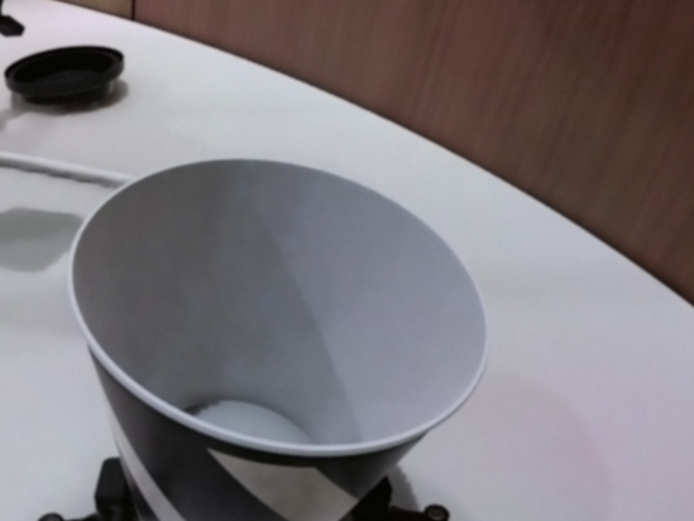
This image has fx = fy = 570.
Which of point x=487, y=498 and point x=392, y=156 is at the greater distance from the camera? point x=392, y=156
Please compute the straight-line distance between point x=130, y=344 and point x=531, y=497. ~15.8 centimetres
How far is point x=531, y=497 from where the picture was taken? ~20.1 centimetres
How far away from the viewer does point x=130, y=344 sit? ~14.5 centimetres
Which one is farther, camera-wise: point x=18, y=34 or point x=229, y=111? point x=229, y=111
